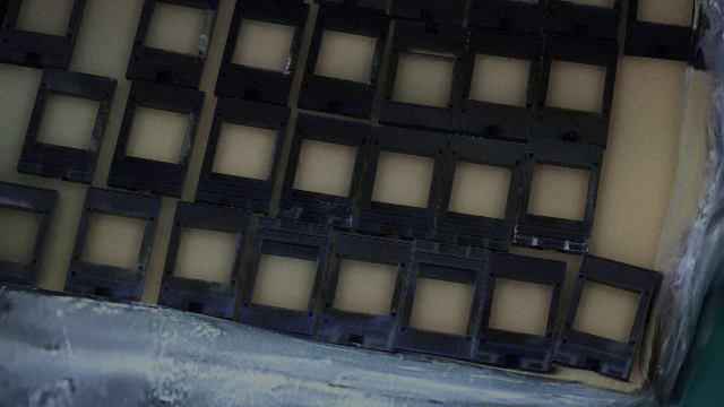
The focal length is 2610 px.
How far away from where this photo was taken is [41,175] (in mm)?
1811

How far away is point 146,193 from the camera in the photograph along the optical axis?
5.923 ft

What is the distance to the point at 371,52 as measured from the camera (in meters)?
1.84

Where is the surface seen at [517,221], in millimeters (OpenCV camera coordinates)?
(106, 12, 1778)

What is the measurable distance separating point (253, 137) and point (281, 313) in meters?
0.14

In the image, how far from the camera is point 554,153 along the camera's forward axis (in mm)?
1797

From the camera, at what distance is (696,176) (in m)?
1.77

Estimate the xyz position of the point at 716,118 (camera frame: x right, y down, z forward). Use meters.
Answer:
(0.243, -0.059, 1.790)

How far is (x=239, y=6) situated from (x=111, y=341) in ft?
0.89

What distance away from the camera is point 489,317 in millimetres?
1752

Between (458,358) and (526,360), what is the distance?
1.78 inches

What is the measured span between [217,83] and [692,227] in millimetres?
346

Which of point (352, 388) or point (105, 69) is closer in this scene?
point (352, 388)

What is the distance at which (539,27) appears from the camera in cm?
183.6

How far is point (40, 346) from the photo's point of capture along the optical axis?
1736 millimetres

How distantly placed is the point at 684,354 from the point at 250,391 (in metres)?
0.29

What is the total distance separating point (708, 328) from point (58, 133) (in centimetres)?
47.0

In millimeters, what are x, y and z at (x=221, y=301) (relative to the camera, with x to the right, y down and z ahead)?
(-95, 66, 1763)

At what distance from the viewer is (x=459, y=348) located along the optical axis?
1744 millimetres
